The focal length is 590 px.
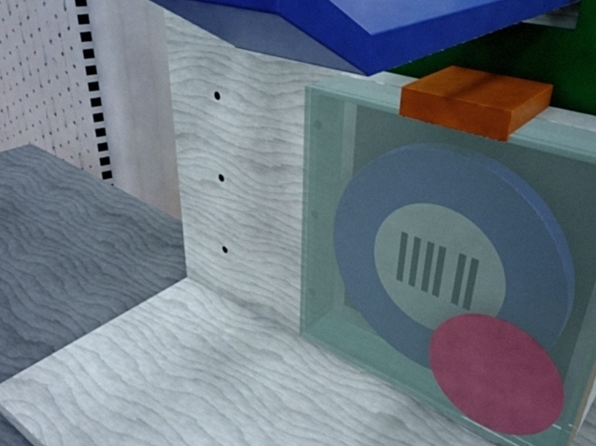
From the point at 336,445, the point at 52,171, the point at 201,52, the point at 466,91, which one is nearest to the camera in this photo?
the point at 466,91

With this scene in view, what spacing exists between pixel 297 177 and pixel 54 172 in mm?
297

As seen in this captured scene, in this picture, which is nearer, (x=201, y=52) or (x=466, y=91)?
(x=466, y=91)

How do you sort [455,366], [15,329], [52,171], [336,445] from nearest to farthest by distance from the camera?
[455,366], [336,445], [15,329], [52,171]

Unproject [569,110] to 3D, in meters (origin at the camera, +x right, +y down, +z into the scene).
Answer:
(0.058, -0.024, 0.126)

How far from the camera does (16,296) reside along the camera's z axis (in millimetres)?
329

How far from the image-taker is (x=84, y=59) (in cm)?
50.3

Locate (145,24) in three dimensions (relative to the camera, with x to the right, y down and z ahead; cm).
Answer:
(-13.0, -17.1, 50.5)

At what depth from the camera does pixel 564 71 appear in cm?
12.4

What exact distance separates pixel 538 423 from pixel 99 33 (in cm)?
46.9

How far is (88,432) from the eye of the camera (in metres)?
0.24

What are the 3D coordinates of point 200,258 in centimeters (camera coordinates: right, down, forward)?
(-5.2, 1.9, 31.6)

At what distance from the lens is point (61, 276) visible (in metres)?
0.35

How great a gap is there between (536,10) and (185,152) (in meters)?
0.21

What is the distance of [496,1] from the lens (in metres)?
0.09

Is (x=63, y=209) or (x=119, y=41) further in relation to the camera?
(x=119, y=41)

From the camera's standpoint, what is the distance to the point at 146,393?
25.5 cm

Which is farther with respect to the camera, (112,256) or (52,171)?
(52,171)

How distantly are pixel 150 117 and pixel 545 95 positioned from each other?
1.527 feet

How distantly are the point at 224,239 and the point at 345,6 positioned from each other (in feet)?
0.73

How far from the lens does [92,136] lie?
1.772ft

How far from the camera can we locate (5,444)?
242 mm
